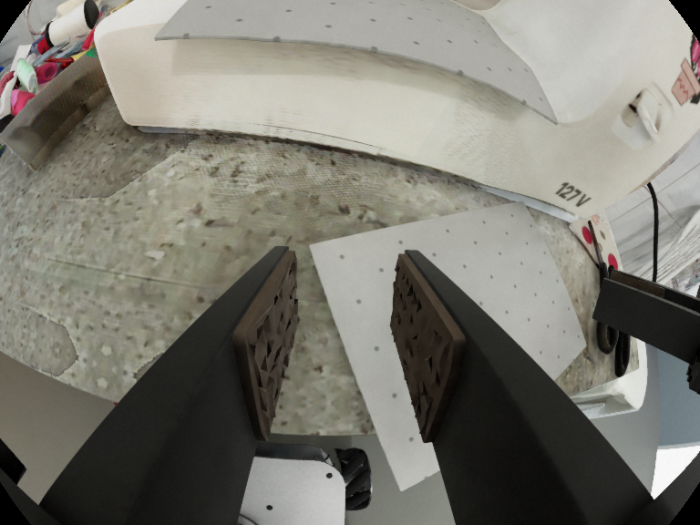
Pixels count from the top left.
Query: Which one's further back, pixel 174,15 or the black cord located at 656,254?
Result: black cord located at 656,254
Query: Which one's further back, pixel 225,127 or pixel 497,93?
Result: pixel 225,127
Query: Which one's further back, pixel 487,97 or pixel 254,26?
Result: pixel 487,97
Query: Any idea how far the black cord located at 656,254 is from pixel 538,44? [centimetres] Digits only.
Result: 22.3
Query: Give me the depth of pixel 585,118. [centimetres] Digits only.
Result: 10.8
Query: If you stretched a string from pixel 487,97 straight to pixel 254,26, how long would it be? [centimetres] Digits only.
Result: 10.2
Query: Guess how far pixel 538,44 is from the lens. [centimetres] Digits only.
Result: 11.4
